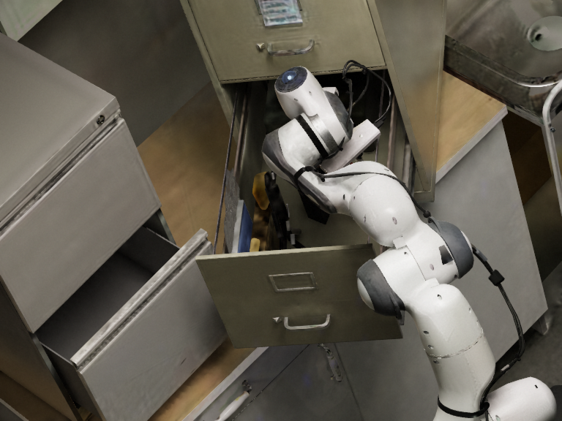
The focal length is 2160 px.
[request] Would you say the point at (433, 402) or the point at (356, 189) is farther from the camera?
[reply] the point at (433, 402)
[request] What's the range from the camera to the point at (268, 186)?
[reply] approximately 4.33 m
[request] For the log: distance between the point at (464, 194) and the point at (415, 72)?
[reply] approximately 0.43 m
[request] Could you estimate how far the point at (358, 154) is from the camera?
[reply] approximately 4.24 m
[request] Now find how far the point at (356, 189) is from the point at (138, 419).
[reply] approximately 0.78 m
